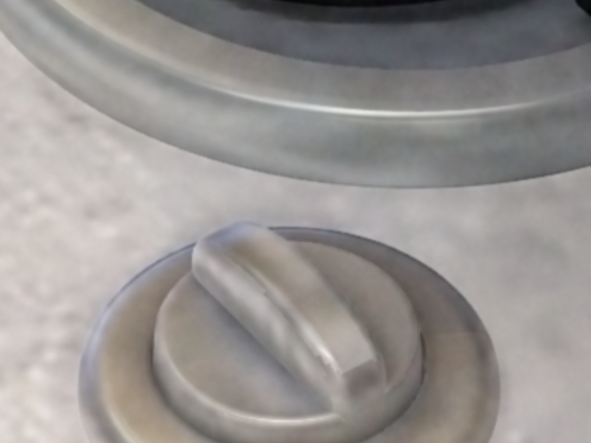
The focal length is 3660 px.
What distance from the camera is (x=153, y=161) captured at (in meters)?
0.510

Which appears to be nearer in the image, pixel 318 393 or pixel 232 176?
pixel 318 393

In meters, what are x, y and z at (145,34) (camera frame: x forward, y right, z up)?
(0.512, -0.021, 0.026)

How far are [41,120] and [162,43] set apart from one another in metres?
0.021

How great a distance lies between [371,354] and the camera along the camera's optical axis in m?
0.458

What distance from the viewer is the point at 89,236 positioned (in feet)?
1.636

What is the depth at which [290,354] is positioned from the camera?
1.513 ft

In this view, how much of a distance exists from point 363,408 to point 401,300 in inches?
0.78

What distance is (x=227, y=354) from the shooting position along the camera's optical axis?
0.466 meters

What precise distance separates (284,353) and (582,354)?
0.145ft

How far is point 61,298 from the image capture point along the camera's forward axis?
0.490 meters

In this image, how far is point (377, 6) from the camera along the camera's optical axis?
1.692 ft

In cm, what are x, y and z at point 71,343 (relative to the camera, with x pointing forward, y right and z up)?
(48.4, -3.0, -1.6)

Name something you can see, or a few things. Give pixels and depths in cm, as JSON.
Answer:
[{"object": "hob knob", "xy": [300, 333], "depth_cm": 45.8}]

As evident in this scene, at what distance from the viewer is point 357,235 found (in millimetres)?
499
